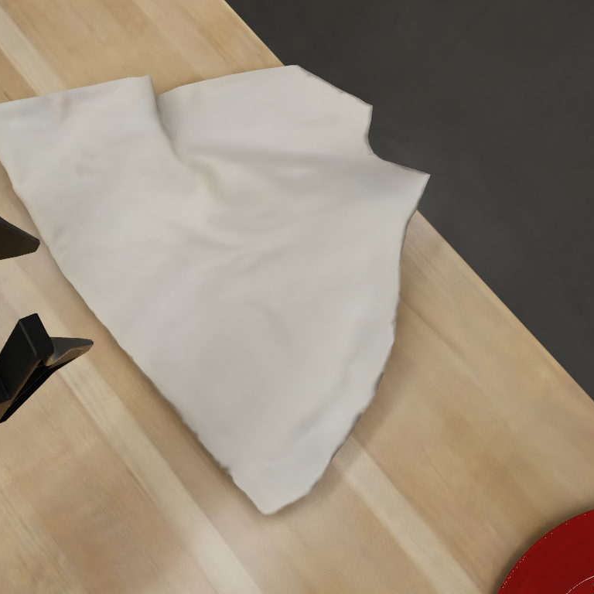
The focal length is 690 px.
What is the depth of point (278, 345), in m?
0.53
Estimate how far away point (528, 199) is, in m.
1.69
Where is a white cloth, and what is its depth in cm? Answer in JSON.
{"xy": [273, 259], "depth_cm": 54.5}
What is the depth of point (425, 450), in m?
0.55
